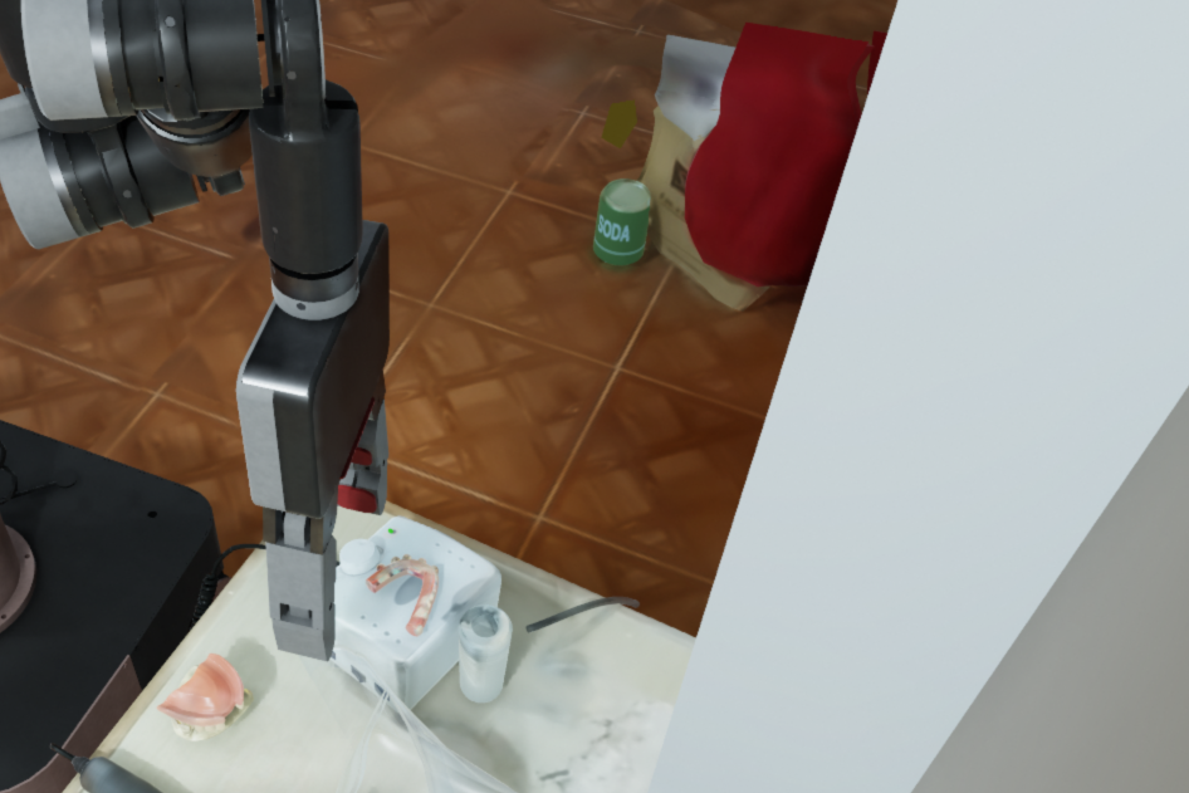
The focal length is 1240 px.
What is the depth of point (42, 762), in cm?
137.2
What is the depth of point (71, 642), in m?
1.472
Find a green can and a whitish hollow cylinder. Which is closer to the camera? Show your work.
Green can: pixel (616, 199), depth ≈ 221.9 cm
Whitish hollow cylinder: pixel (485, 632), depth ≈ 94.9 cm
Compare the depths: 94.9 < 221.9
Closer: whitish hollow cylinder
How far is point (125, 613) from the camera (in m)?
1.499
